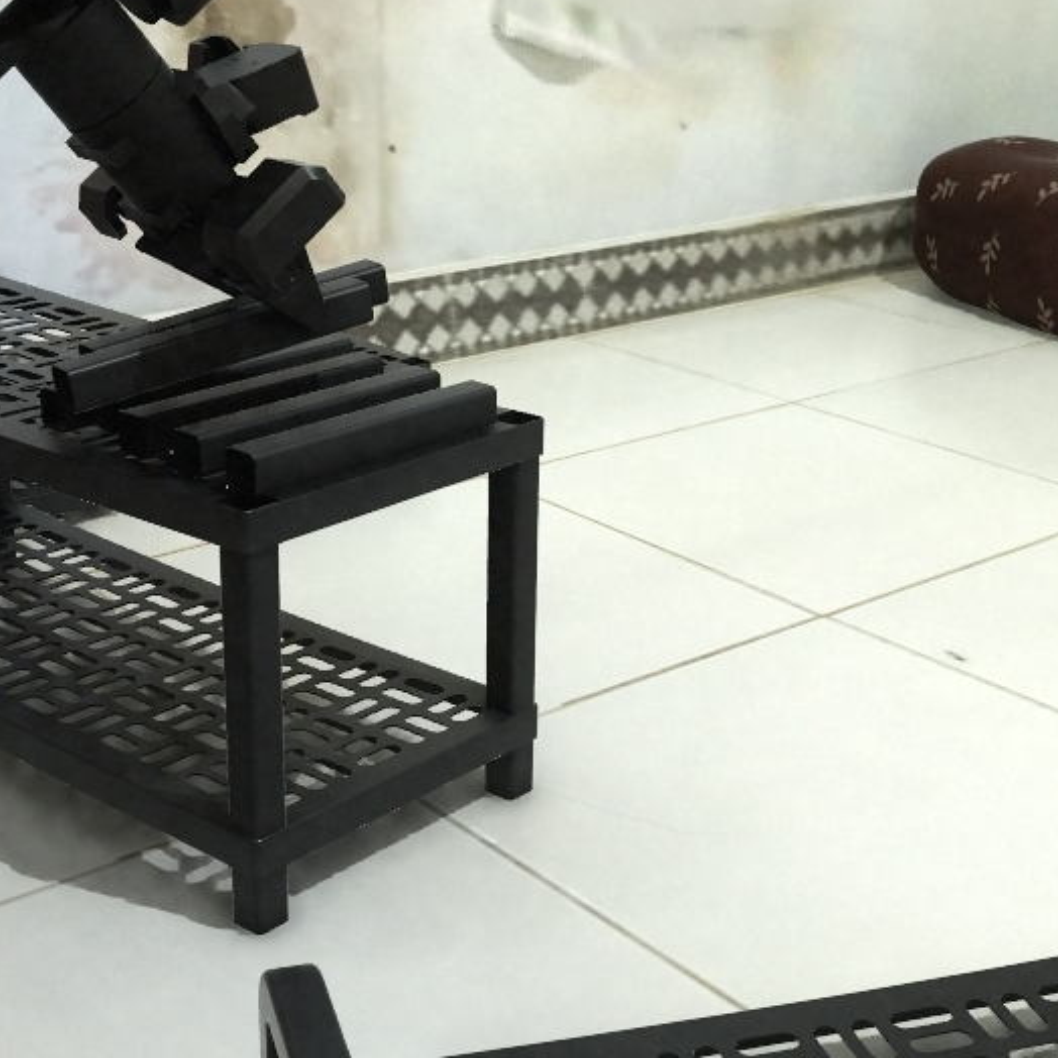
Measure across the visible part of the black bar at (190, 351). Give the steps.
Real span ≈ 17.0 cm
Opposite edges: (56, 391), (371, 298)
Apparent span = √((371 − 56)² + (391 − 298)²) = 328 px
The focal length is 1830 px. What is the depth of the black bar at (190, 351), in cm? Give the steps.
Distance = focal length × real span / apparent span = 1830 × 17.0 / 328 = 94.8 cm
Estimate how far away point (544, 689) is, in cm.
121.5
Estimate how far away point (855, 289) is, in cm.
239.1
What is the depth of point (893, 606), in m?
1.36
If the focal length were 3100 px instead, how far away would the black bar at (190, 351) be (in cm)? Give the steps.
Distance = focal length × real span / apparent span = 3100 × 17.0 / 328 = 160.7 cm
